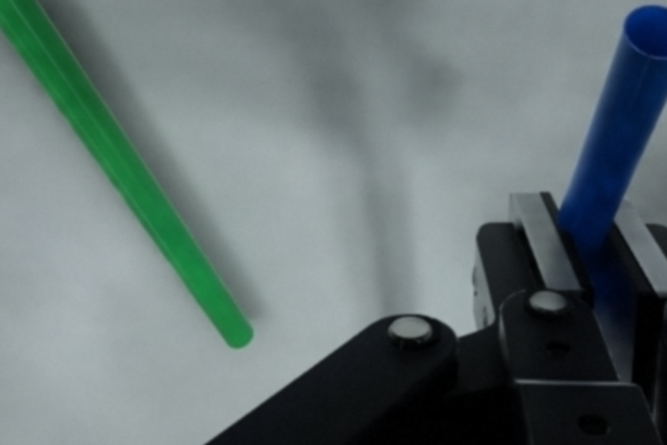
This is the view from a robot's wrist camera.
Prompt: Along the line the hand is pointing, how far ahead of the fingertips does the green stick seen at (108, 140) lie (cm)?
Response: 2.9 centimeters

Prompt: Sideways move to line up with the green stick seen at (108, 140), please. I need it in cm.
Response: 8.5 centimeters left

